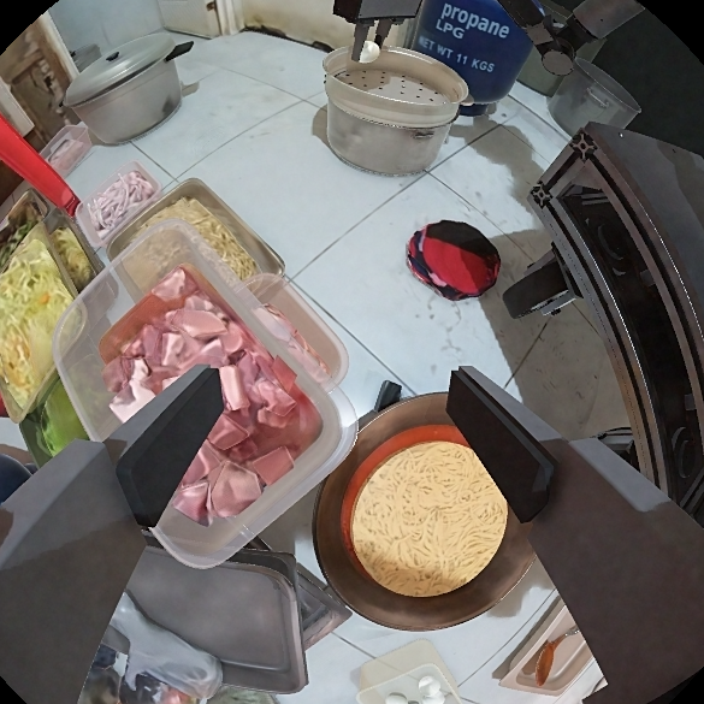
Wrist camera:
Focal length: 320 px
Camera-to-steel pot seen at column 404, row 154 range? ~21 in
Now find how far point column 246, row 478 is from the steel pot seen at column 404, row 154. ~24 in
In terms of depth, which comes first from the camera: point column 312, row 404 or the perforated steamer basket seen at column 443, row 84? Point column 312, row 404
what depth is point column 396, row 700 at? ~13 in
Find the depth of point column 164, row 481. ~2 in
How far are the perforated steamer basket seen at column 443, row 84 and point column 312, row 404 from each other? ~28 in
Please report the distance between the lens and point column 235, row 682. ~11 in
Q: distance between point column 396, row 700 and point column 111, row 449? ~27 in
